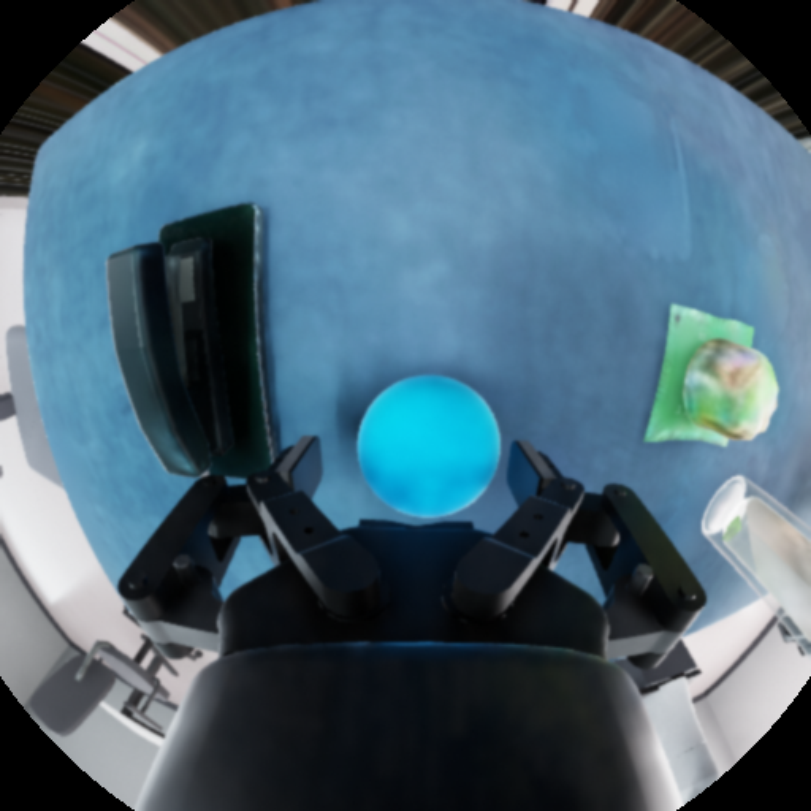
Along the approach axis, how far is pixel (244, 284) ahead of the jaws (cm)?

2.2

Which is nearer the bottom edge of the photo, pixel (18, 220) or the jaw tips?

the jaw tips

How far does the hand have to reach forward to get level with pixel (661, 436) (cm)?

2.4

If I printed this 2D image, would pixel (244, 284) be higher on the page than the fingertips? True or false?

true

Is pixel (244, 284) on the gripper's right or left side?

left

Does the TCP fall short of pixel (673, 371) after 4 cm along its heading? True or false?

false

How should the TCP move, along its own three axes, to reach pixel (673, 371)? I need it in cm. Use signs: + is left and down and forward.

(-16.0, -3.9, 2.3)

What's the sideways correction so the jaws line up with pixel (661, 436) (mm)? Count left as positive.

-160

